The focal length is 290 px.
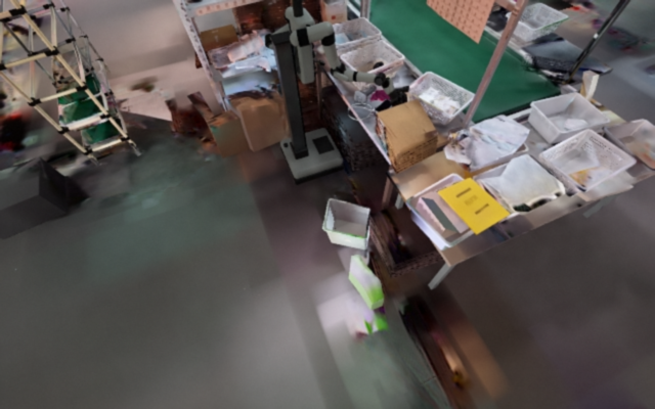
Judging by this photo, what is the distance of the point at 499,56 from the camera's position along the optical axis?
57.90 inches

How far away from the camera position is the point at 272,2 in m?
2.50

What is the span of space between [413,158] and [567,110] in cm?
129.4

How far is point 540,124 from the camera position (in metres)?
1.95

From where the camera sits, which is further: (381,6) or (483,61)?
(381,6)

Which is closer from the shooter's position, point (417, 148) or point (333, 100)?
point (417, 148)

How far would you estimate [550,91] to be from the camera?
2124 mm

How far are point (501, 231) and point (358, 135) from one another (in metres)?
1.35

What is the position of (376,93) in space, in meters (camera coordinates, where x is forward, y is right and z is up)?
(2.145, 0.357, 0.817)

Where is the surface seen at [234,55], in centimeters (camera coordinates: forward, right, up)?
(245.3, -77.9, 125.3)

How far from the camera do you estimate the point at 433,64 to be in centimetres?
235.7

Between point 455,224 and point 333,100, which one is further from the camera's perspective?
point 333,100

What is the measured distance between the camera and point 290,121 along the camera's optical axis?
2286 mm

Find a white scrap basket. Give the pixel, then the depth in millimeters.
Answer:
[470,96], 1963 millimeters

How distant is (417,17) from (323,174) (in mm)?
1748

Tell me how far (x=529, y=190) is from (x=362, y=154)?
4.359 ft

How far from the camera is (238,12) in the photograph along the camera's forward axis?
96.72 inches

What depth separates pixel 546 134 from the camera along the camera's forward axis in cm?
192.9

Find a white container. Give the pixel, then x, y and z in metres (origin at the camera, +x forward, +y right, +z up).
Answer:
[542,120], at (1.917, 1.416, 0.555)
